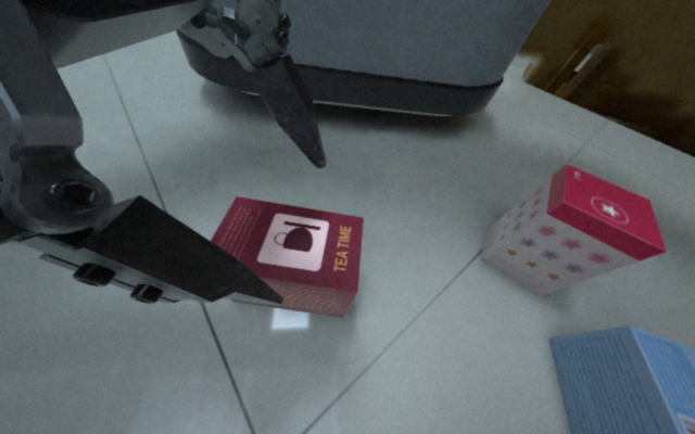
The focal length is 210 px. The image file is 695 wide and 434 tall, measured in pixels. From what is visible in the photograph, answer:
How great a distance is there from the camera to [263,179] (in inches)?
11.40

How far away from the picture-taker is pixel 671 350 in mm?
150

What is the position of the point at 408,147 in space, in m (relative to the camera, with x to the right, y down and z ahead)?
(0.111, -0.126, 0.382)

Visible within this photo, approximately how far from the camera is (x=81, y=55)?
0.163 ft

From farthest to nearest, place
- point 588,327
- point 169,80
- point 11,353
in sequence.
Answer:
point 169,80
point 588,327
point 11,353

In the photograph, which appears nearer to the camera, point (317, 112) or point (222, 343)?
point (222, 343)

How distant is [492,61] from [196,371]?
0.502 meters

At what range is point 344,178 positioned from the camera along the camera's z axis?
31.1 cm

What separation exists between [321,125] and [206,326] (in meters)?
0.341

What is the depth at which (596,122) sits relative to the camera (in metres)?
0.566

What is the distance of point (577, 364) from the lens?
18.0 centimetres

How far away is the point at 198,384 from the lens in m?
0.159

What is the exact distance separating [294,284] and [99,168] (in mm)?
322

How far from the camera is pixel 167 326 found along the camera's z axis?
178 mm

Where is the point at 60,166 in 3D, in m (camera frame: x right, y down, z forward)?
(-0.045, -0.008, 0.033)

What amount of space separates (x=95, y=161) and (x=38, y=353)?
227 mm

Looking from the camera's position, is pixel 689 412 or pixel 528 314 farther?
pixel 528 314
